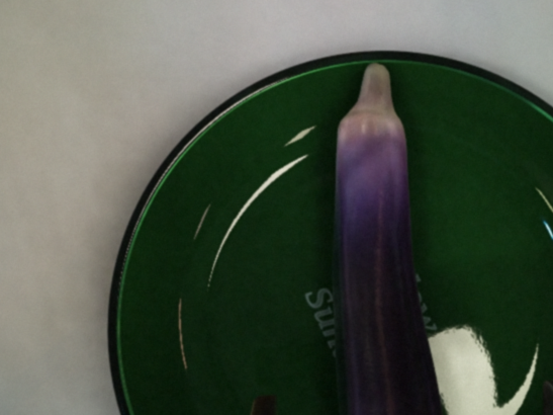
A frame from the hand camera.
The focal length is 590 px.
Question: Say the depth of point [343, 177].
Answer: 9.6 inches

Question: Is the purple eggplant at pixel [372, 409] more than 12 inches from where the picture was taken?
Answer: no

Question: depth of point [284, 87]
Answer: 10.0 inches

